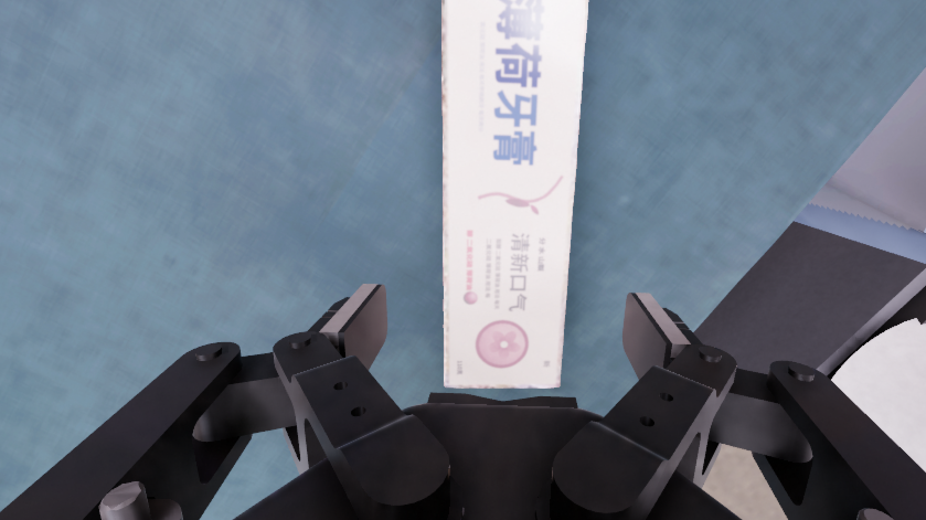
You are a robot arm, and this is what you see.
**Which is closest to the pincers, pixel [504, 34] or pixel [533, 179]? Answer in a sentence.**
Pixel [533, 179] is closer.

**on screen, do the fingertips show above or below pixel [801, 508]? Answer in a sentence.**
In the camera image, the fingertips are above pixel [801, 508].

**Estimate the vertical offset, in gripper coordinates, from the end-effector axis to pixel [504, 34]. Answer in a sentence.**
In gripper coordinates, the vertical correction needed to align with pixel [504, 34] is 10.1 cm up.

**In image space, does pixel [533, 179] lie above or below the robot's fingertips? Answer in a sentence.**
Pixel [533, 179] appears above the robot's fingertips in the image.

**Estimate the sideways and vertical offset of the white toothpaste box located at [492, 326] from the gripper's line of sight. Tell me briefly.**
Roughly 0.7 cm left and 3.1 cm down.

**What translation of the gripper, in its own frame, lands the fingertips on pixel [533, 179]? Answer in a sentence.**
Move the gripper 1.2 cm right, 4.1 cm up and 4.4 cm forward.

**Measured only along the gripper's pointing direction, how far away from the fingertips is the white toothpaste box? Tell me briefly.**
Roughly 4.3 cm.

